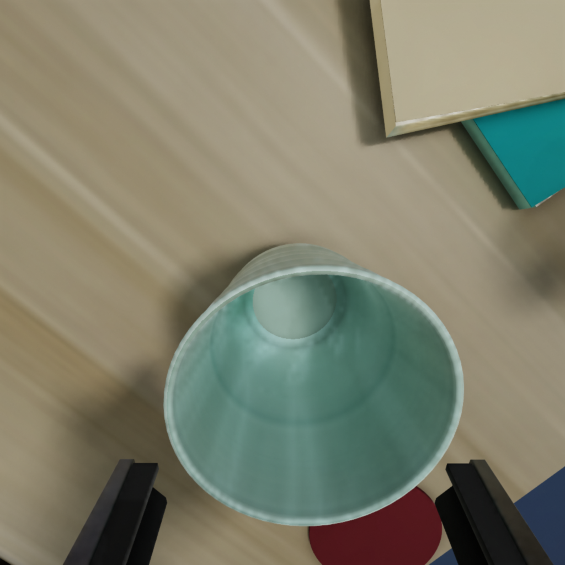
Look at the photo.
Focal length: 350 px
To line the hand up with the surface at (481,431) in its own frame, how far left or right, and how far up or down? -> right 12.3 cm and down 8.0 cm
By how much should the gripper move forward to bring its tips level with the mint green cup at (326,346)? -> 7.2 cm
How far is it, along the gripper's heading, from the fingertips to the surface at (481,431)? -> 7.1 cm
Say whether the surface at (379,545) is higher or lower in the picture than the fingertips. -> lower
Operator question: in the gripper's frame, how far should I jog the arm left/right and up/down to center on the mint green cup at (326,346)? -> right 1.9 cm and down 1.2 cm
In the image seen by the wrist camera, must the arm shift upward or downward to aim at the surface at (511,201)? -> up
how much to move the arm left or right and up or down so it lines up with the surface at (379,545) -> right 6.2 cm and down 16.6 cm
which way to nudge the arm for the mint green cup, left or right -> right
